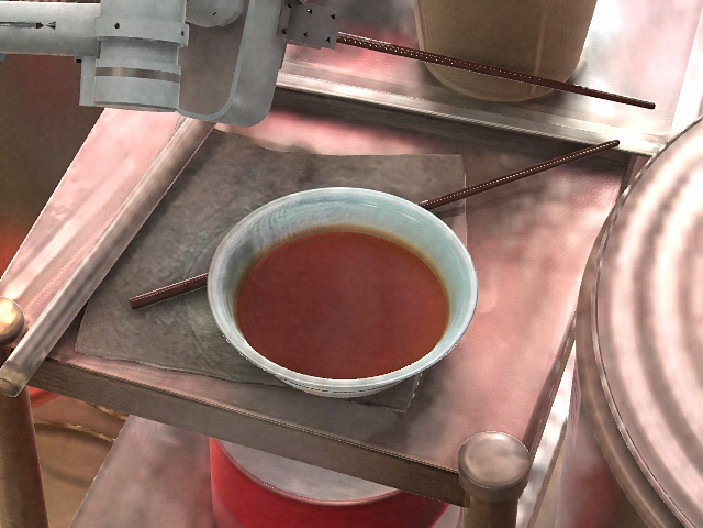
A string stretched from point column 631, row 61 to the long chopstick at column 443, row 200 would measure 0.2 m.
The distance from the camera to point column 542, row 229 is 1.6 m.
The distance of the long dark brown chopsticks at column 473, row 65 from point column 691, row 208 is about 0.2 m.
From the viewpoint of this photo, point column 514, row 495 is 1.5 m away.
